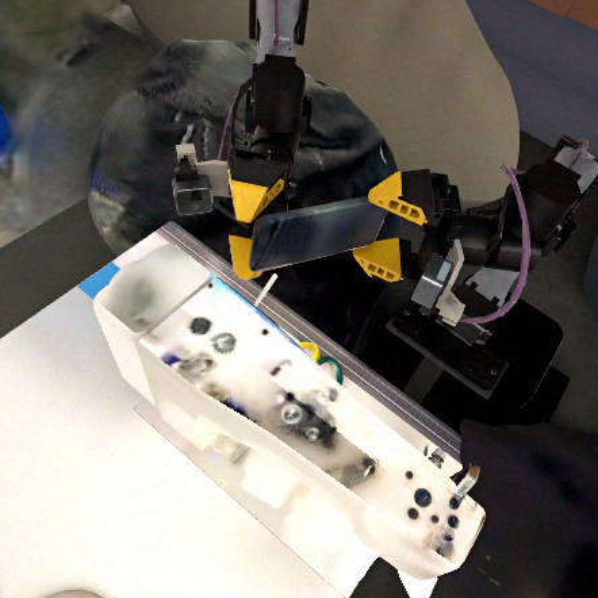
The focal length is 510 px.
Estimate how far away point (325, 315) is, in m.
1.152
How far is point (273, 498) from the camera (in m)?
0.728
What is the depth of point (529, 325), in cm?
135.1
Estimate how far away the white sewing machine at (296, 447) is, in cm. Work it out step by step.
Real size ≈ 49.4 cm
Endpoints: (93, 299), (459, 566)
Apparent size = sqrt((459 - 93)^2 + (566 - 299)^2) = 453 px
Distance from the camera = focal length * real size / apparent size = 510 * 49.4 / 453 = 55.6 cm
